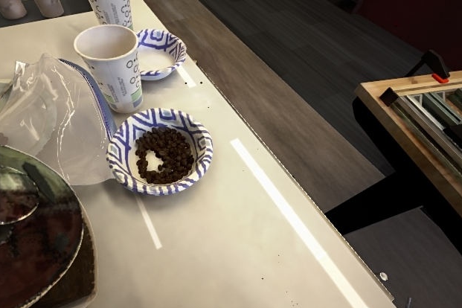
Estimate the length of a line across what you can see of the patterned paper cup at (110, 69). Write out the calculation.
True size ≈ 7.7 cm
Opposite edges: (95, 79), (137, 53)
Size in pixels = sqrt((137 - 95)^2 + (79 - 53)^2) = 49 px
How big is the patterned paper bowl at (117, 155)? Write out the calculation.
True size ≈ 14.9 cm
Opposite edges: (125, 187), (194, 117)
Size in pixels = sqrt((194 - 125)^2 + (187 - 117)^2) = 98 px
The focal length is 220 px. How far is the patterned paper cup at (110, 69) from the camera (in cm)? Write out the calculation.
Distance from the camera = focal length * true size / size in pixels = 220 * 7.7 / 49 = 34.6 cm
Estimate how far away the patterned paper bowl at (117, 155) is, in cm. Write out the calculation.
Distance from the camera = focal length * true size / size in pixels = 220 * 14.9 / 98 = 33.4 cm
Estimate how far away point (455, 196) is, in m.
0.47
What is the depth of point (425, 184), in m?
0.53
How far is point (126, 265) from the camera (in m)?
0.26
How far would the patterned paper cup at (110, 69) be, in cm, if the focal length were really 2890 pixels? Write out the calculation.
Distance from the camera = focal length * true size / size in pixels = 2890 * 7.7 / 49 = 454.1 cm
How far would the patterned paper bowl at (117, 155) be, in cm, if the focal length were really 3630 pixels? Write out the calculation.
Distance from the camera = focal length * true size / size in pixels = 3630 * 14.9 / 98 = 551.9 cm
